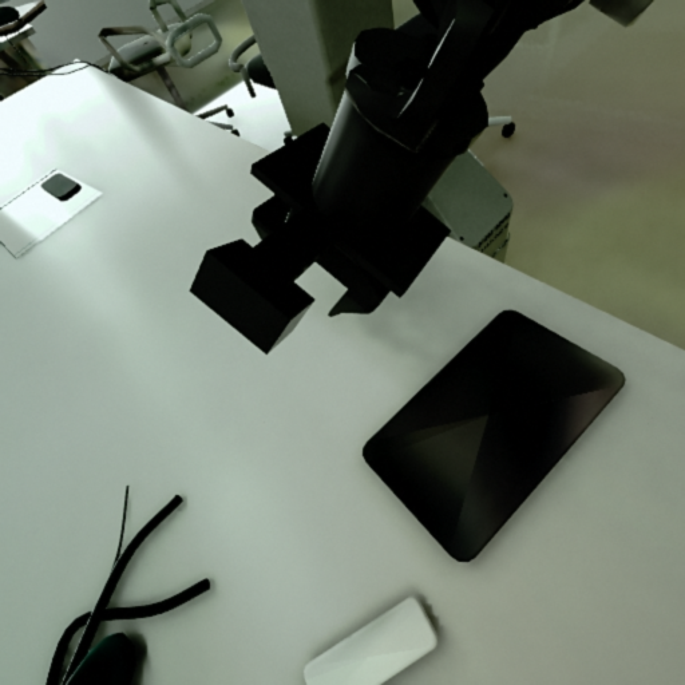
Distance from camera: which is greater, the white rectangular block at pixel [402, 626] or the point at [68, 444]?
the point at [68, 444]
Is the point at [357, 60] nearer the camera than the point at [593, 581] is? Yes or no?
yes
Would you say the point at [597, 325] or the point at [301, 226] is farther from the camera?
the point at [597, 325]
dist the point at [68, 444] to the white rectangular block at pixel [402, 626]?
about 333 mm
